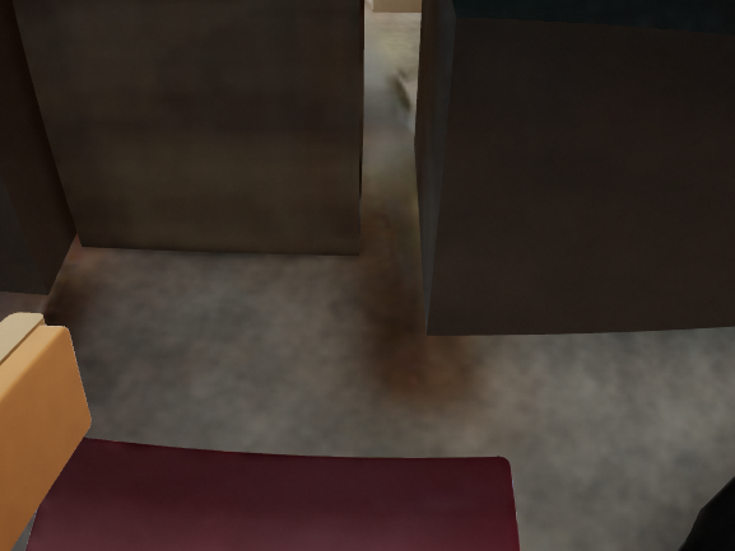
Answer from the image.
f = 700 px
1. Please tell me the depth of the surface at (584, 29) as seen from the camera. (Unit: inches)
27.0 in.
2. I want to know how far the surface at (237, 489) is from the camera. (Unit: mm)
About 391 mm from the camera.
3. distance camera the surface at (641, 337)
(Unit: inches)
About 40.8 in from the camera.
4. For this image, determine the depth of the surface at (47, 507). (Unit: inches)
About 14.7 in from the camera.
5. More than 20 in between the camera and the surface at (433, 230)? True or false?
true
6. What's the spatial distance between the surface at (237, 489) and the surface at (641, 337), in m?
That's roughly 0.817 m.
